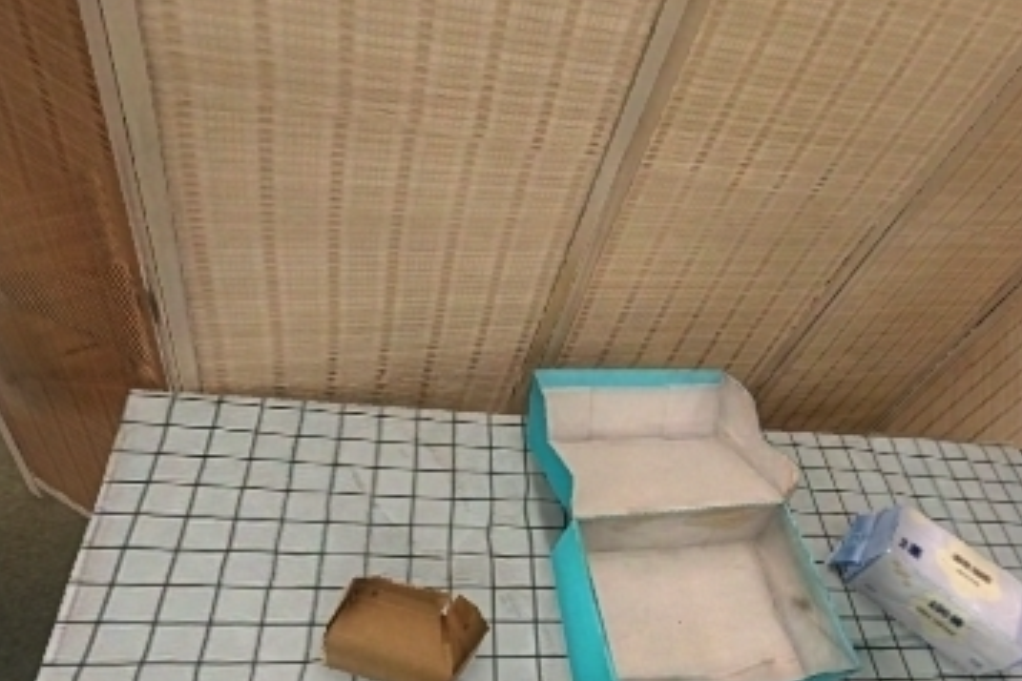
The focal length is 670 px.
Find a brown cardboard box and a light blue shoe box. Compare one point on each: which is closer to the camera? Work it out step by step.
Brown cardboard box: pixel (396, 622), depth ≈ 60.9 cm
Light blue shoe box: pixel (734, 556), depth ≈ 85.7 cm
Comparison: 60.9 < 85.7
Answer: brown cardboard box
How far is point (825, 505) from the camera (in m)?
0.958
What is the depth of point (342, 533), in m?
0.740
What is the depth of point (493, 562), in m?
0.767
